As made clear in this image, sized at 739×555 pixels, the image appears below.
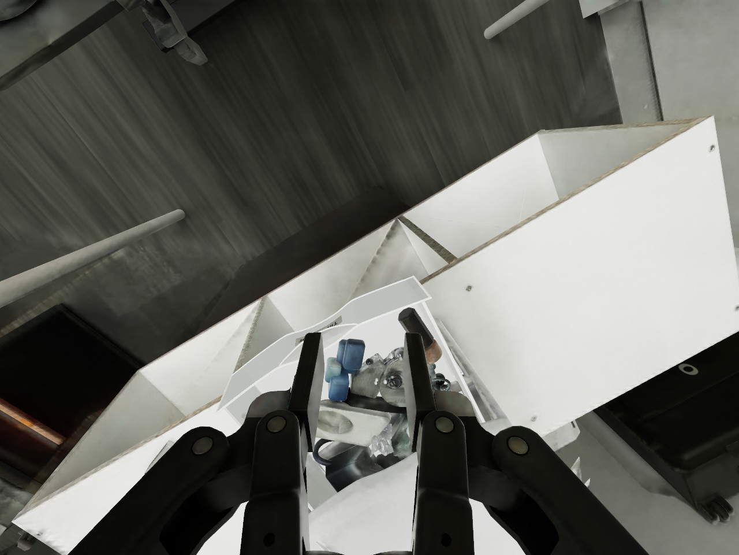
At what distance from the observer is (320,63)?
104.1 centimetres

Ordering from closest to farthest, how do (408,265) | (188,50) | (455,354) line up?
(455,354)
(188,50)
(408,265)

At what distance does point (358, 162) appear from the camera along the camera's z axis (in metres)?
1.15

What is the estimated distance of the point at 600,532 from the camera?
7.6 centimetres

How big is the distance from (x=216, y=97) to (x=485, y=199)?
33.08 inches

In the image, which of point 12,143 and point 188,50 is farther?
point 12,143

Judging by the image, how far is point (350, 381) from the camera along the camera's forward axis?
0.28 meters

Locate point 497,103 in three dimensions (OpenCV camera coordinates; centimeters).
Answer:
(41.1, -55.7, 114.3)

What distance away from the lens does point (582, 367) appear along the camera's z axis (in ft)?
1.52

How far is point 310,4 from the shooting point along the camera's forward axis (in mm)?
989

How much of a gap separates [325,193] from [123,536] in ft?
3.75

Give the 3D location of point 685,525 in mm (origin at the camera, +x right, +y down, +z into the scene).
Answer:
(864, 676, 973)

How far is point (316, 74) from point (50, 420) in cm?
118.1

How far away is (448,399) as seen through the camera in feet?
0.37

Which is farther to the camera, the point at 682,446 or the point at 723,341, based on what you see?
the point at 723,341

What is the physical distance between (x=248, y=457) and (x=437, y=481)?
5.1cm

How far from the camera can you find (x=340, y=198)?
117.8 centimetres
